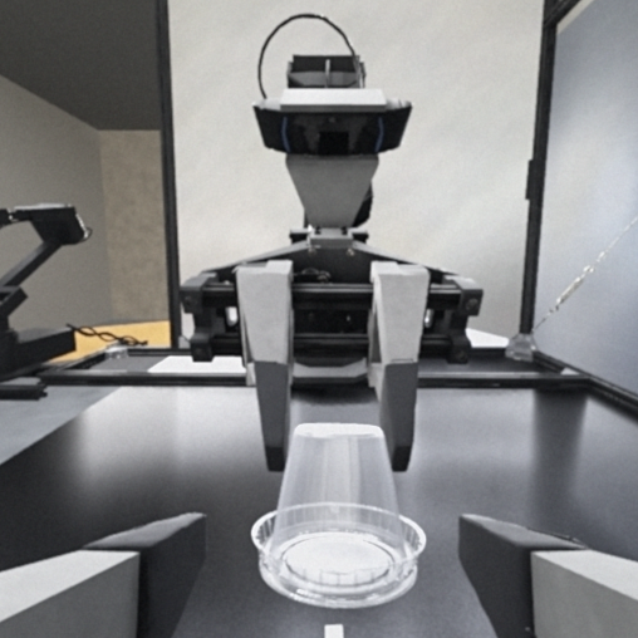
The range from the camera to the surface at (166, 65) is 606 millimeters.
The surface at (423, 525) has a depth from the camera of 264 millimeters.
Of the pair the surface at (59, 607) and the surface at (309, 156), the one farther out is the surface at (309, 156).
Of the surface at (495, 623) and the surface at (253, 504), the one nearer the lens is the surface at (495, 623).
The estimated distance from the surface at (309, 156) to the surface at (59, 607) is 201 millimeters.
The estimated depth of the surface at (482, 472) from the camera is 325 millimeters.
